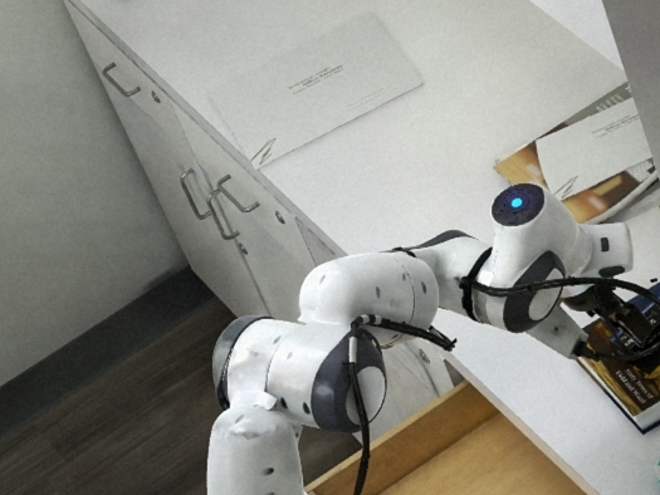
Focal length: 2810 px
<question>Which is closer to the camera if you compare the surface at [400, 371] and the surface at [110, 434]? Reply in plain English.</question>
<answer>The closer one is the surface at [400, 371].</answer>
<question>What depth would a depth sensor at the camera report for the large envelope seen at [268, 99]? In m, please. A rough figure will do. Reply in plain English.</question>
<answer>Roughly 4.5 meters from the viewpoint.</answer>
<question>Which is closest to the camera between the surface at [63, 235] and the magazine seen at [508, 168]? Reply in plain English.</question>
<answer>Going with the magazine seen at [508, 168].</answer>
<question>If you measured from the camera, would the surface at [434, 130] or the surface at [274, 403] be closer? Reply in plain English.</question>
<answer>The surface at [274, 403] is nearer.</answer>
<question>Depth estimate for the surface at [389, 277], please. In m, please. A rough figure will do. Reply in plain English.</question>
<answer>It's about 3.3 meters away.</answer>
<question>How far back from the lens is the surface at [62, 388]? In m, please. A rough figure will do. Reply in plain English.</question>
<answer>Approximately 5.5 meters.</answer>
